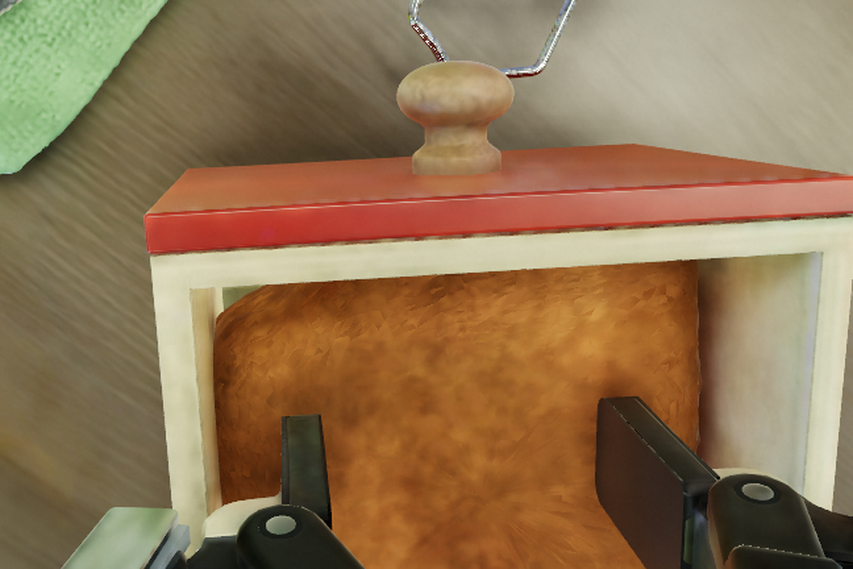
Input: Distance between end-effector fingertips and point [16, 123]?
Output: around 13.1 centimetres
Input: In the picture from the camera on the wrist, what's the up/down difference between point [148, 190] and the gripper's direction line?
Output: up by 3.8 centimetres
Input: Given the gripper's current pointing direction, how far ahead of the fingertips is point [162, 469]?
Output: around 7.1 centimetres
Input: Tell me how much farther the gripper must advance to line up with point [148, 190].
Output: around 7.3 centimetres
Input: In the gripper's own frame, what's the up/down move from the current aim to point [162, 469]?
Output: down by 3.9 centimetres
